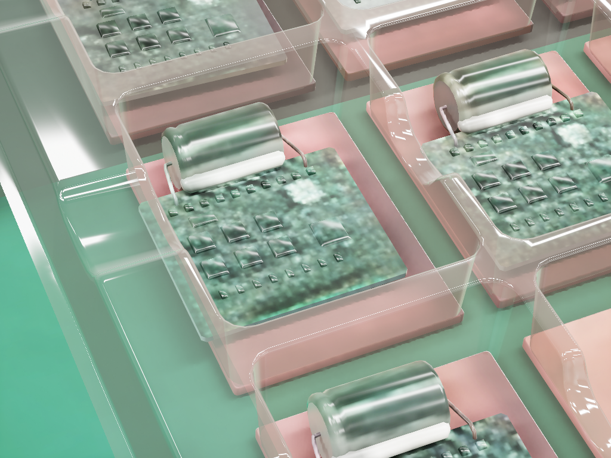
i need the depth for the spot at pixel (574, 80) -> 413 millimetres
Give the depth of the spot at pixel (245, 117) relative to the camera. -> 373 millimetres
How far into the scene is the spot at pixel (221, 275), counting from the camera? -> 353 millimetres
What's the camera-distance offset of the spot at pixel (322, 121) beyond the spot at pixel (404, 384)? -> 79 millimetres
